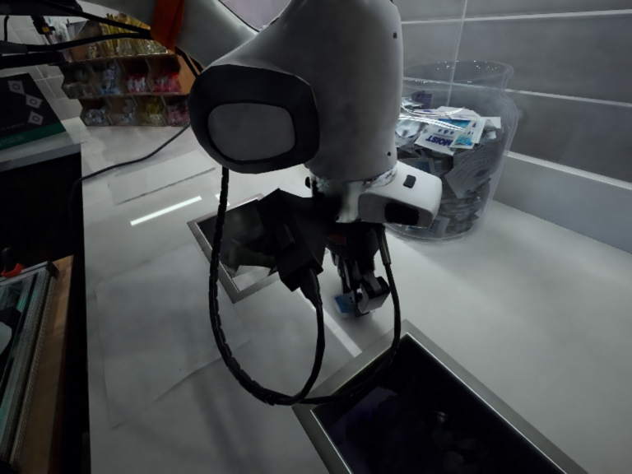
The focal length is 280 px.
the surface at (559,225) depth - 0.509 m
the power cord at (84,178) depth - 0.876 m
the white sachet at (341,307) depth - 0.411 m
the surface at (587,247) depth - 0.462 m
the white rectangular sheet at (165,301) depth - 0.456 m
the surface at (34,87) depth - 1.251 m
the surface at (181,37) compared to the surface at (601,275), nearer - the surface at (181,37)
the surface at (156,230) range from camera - 0.626 m
